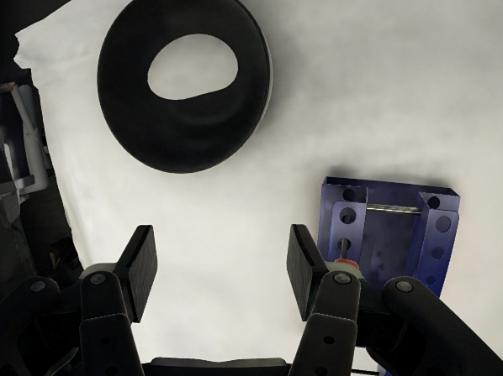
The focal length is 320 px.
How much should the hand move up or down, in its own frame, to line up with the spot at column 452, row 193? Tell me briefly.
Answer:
Move 0.013 metres down.
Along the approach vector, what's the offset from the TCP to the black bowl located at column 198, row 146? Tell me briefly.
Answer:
0.189 metres or so.
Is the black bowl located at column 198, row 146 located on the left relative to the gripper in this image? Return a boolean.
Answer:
True
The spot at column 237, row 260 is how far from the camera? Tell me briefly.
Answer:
Roughly 0.349 metres.
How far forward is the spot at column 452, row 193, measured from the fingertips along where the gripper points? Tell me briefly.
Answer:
0.099 metres ahead.
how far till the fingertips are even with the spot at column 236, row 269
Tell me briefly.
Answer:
Approx. 0.177 metres.
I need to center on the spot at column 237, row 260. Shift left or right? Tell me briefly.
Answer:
Right for the spot at column 237, row 260.
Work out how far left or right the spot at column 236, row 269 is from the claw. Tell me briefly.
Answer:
Probably 0.013 metres to the right.
